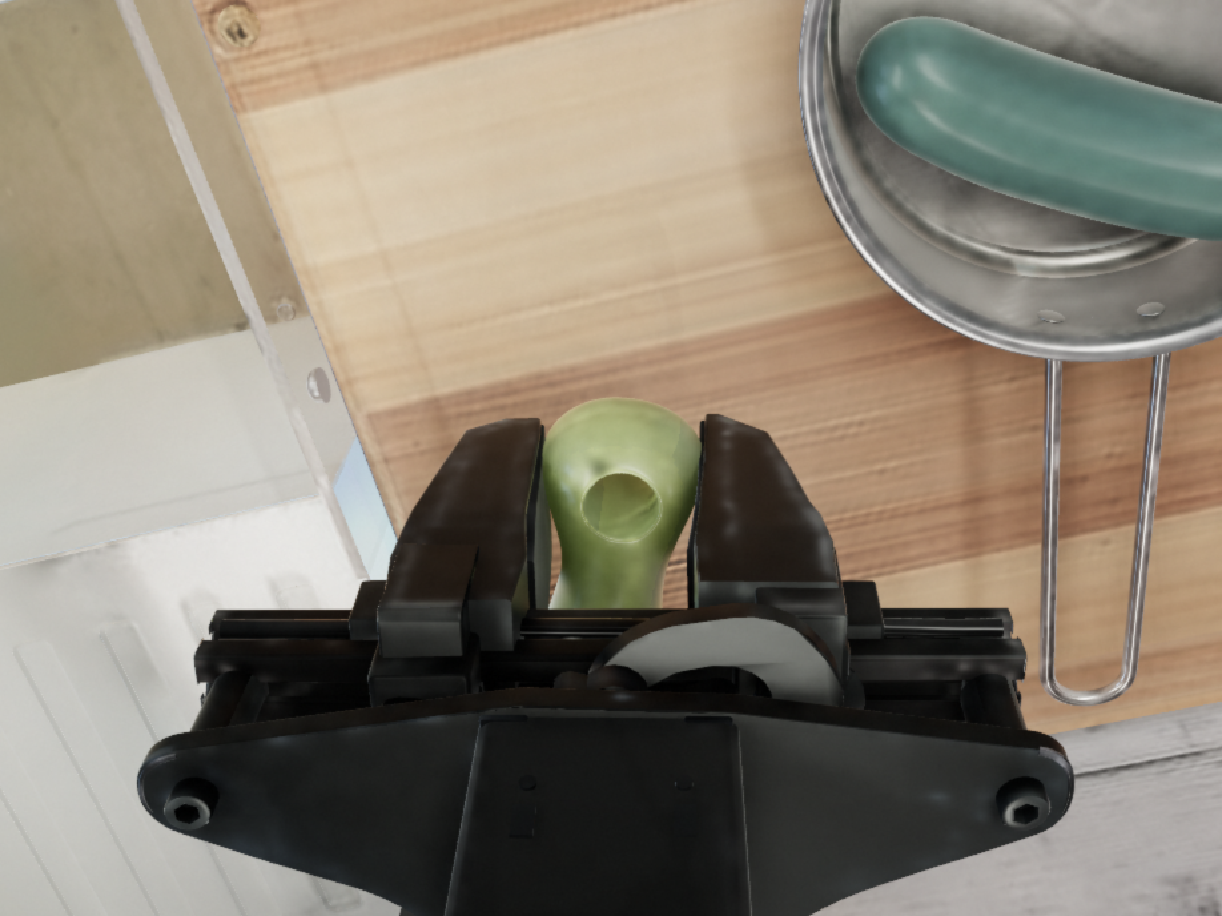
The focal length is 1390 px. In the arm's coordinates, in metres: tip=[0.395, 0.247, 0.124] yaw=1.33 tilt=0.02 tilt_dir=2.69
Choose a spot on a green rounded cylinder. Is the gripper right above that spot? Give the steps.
Green rounded cylinder: at (971, 113)
Going straight down, the gripper lands at: (635, 347)
Gap right in the image: about 0.052 m
Gap up in the image: about 0.051 m
Image right, in the arm's axes = (cos(yaw), sin(yaw)) = (cos(1.33), sin(1.33)) = (0.238, 0.971)
Image up, in the arm's axes = (-sin(yaw), cos(yaw)) = (-0.971, 0.238)
Move = gap right * image right + gap up * image up = 0.052 * (0.238, 0.971) + 0.051 * (-0.971, 0.238) = (-0.037, 0.063) m
Goal = tip + move = (0.395, 0.247) + (-0.037, 0.063) = (0.358, 0.310) m
Length of the move = sqrt((-0.037)^2 + 0.063^2) = 0.073 m
Lined up (within 0.02 m)? 0.073 >= 0.02, so no
